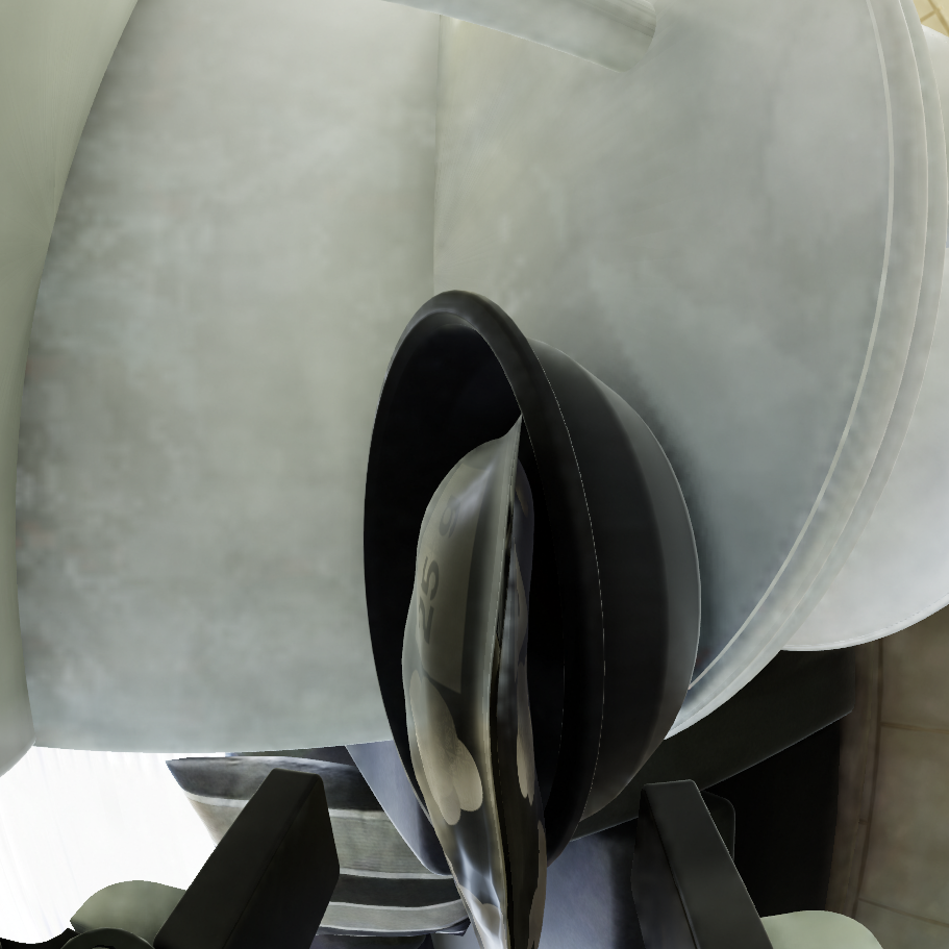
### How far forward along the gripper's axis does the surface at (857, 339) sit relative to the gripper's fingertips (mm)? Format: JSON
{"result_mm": 36}

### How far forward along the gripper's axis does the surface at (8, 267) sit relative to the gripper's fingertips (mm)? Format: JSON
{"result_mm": 124}

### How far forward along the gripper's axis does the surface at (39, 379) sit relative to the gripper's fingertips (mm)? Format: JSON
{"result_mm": 163}

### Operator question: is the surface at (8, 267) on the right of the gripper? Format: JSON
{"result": false}

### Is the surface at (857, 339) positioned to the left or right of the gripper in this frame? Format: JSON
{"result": "right"}

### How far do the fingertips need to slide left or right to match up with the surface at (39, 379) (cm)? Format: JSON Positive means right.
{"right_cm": -24.7}

